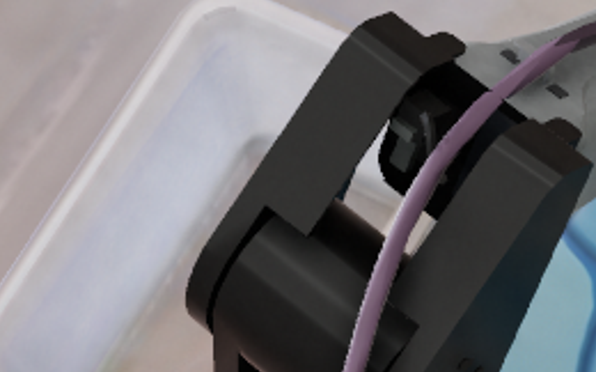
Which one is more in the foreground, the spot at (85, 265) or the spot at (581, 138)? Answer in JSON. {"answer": "spot at (581, 138)"}
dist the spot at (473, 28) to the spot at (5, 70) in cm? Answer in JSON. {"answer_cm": 29}
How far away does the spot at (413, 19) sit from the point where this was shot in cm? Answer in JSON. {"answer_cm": 250}
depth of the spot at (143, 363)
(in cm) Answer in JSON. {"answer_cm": 240}
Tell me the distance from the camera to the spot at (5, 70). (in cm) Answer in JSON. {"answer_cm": 251}
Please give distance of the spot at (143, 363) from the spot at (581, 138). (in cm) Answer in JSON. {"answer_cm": 107}
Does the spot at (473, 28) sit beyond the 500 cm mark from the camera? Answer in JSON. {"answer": false}
